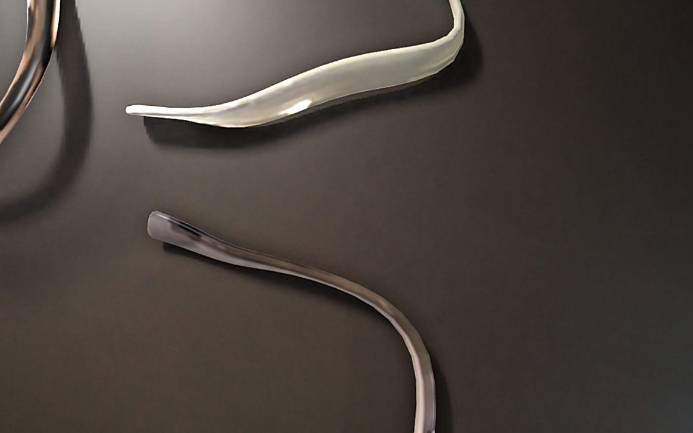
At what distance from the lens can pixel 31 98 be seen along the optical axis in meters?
0.148

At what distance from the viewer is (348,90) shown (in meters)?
0.157

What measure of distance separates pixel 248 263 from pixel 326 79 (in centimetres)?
4.9

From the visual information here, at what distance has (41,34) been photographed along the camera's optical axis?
15.4 centimetres

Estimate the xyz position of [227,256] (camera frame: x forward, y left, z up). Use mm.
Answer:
(154, 29, -10)

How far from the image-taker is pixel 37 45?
15.2 centimetres

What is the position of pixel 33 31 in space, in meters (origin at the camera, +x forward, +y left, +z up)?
(0.154, 0.077, 0.046)

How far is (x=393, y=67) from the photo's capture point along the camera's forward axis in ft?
0.501

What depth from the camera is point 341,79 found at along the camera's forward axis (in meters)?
0.153

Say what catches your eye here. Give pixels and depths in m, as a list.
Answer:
- translucent strip (340, 71): 0.151 m

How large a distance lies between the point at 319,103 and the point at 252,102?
0.017m

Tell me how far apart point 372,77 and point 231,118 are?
3.6 cm

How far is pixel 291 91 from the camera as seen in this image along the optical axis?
5.99 inches

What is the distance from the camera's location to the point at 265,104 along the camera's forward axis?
0.503 feet
